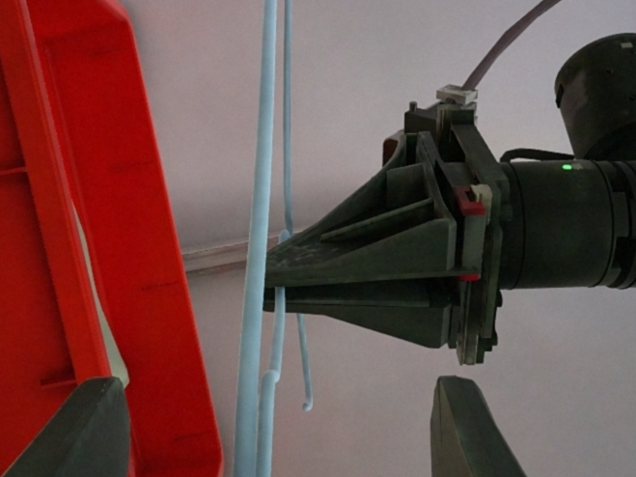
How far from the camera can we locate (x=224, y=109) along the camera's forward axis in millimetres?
713

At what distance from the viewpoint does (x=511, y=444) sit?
25.72 inches

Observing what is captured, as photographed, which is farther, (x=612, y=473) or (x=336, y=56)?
(x=336, y=56)

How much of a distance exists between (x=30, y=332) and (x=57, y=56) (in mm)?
330

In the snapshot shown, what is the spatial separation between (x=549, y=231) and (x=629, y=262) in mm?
40

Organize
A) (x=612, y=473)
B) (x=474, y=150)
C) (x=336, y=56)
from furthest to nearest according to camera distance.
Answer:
1. (x=336, y=56)
2. (x=612, y=473)
3. (x=474, y=150)

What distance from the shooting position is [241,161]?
762 millimetres

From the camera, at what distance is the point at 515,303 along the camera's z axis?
0.762 meters

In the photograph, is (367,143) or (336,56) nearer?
(336,56)

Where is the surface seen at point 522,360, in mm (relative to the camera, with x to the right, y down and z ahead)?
(212, 127, 713)

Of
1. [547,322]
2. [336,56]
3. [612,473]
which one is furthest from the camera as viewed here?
[547,322]

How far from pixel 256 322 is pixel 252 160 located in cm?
64.9

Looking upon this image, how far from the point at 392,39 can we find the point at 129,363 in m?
0.404

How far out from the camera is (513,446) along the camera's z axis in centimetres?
65.2

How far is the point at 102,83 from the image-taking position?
2.049ft

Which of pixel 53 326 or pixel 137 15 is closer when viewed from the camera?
pixel 53 326

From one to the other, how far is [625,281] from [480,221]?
87 mm

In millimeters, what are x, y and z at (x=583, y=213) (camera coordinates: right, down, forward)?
(109, -10, 280)

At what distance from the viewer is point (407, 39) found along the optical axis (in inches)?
26.98

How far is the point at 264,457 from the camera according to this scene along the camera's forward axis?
0.157 meters

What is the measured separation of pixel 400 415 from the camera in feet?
2.261

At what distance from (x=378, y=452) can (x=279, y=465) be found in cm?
9.7

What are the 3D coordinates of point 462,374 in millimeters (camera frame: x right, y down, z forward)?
(150, 140, 712)
